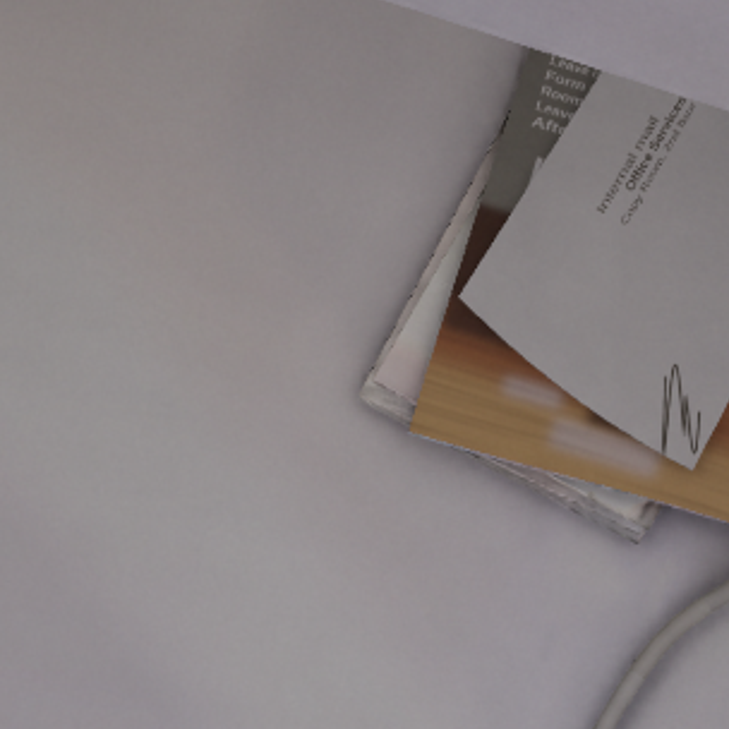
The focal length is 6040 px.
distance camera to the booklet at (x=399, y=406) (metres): 3.08
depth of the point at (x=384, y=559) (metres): 3.06
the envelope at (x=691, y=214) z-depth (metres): 3.10
